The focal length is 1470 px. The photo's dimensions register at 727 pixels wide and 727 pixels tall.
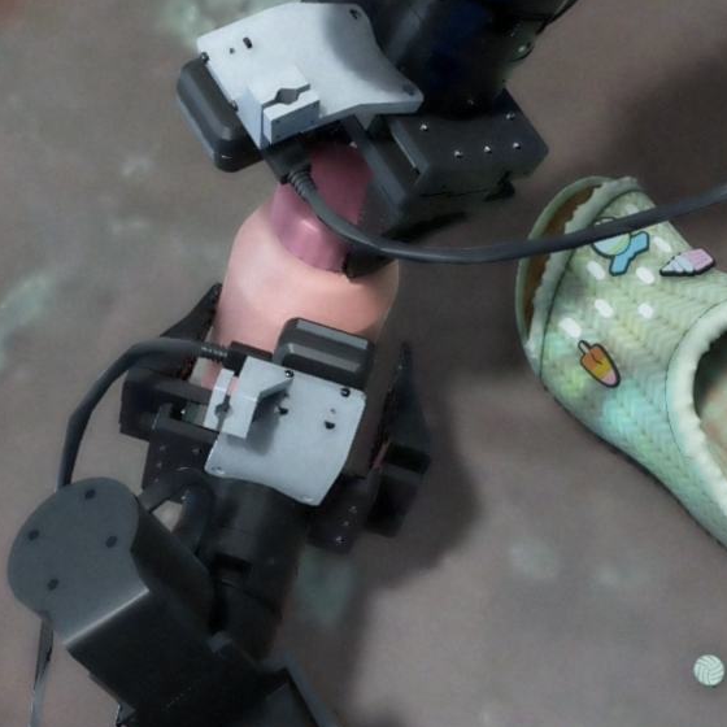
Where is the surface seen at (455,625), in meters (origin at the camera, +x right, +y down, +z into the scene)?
(0.049, 0.139, 0.794)

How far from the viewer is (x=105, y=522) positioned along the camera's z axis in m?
0.556

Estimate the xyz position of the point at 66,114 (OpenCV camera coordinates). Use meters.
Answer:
(-0.188, -0.158, 0.934)

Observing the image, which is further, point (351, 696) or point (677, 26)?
point (677, 26)

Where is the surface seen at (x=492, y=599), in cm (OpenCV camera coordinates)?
(6.9, 12.6, 79.5)

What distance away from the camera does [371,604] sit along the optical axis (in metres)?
0.806

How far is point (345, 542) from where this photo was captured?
2.253 ft

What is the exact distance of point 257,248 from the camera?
64.7 centimetres

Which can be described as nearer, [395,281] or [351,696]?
[395,281]

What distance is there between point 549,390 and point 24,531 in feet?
1.138

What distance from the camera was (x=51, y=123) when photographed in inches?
36.78

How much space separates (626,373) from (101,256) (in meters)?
0.339

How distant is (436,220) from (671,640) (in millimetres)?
288

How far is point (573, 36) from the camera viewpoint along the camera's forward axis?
0.886m

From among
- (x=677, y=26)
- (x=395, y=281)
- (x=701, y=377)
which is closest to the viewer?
(x=395, y=281)

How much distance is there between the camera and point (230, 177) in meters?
0.900

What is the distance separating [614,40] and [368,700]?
412 mm

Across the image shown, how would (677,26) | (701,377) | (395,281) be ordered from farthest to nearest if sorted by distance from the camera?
(677,26)
(701,377)
(395,281)

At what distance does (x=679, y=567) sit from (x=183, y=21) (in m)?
0.461

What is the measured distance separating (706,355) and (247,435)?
0.964ft

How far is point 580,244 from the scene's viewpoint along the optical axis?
0.528 metres

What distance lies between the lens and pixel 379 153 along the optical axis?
0.562 m
